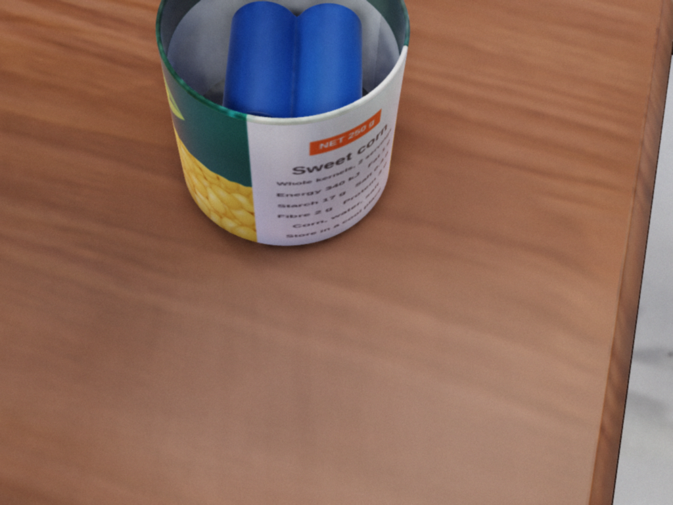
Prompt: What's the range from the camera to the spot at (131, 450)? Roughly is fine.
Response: 20 cm.

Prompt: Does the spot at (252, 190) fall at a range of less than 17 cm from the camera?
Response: No.

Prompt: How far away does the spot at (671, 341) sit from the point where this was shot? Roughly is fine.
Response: 106 cm.

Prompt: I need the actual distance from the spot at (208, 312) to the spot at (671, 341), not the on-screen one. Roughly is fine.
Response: 96 cm.

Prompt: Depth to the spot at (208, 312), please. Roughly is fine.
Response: 22 cm.

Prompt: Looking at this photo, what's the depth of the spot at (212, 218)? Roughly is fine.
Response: 23 cm.

